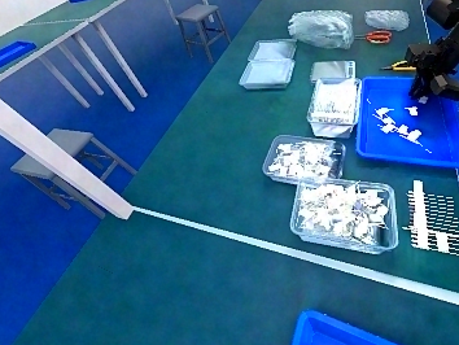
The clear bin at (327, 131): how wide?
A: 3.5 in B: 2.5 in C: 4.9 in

C: 4.9 in

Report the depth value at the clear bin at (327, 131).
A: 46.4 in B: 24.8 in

B: 24.8 in

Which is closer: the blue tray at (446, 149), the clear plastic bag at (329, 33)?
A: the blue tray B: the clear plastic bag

A: the blue tray

